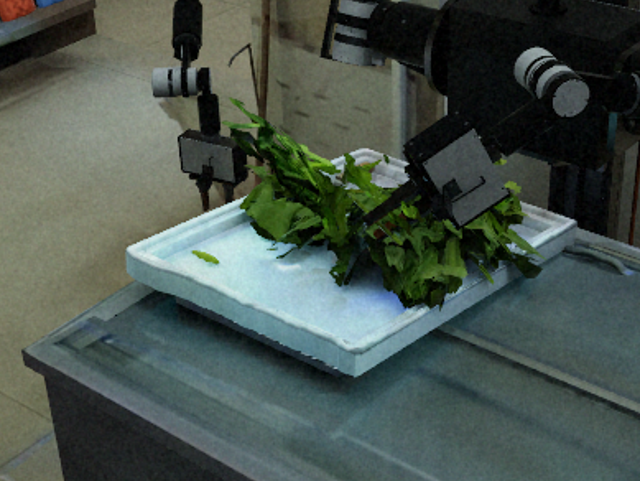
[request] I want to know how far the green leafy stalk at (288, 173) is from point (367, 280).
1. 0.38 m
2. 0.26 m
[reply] 2. 0.26 m
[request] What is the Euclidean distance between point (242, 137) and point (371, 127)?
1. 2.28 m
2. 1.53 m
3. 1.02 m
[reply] 2. 1.53 m
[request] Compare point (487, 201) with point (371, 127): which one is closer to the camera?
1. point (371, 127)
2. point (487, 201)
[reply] 2. point (487, 201)
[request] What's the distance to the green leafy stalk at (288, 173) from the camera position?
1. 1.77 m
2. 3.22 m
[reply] 1. 1.77 m
